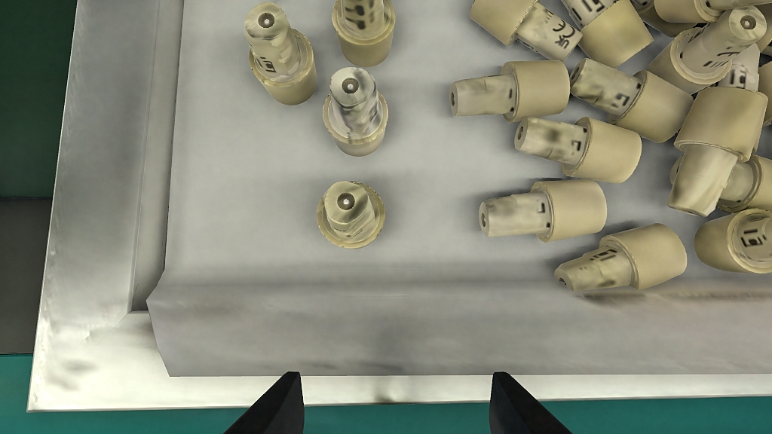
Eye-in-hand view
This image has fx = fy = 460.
Need to align with the component seen at x=551, y=210: what's my horizontal and vertical correction in centimetres? Just the number. Positive means left and down.
Answer: (-5.1, -1.9)
Need to align with the beige component seen at x=733, y=115: what's my horizontal and vertical correction in centimetres? Just the number. Count left and down as positive.
Answer: (-10.3, -5.0)
Need to align with the spot at pixel x=588, y=189: what's my horizontal and vertical correction in centimetres? Just the number. Count left and down as positive.
Answer: (-6.4, -2.4)
Need to align with the spot at pixel x=626, y=156: what's my horizontal and vertical correction in centimetres? Just the number. Use signs: + is left and down.
Answer: (-7.8, -3.4)
Tell me whether the jaws would still fall short of the component seen at x=551, y=210 once pushed 9 centimetres along their axis.
Answer: No.
On which side, left or right, of the fingers is the spot at pixel x=231, y=270?
Answer: left
Compute the distance along the gripper's forward axis from the finger tips to the spot at pixel x=588, y=189. Measure in centimetres. Just the number.
Answer: 6.6
How much farther forward along the gripper's pointing direction is the beige component seen at x=733, y=115 than the fingertips in centimetres? Just the number.
Answer: 6.4
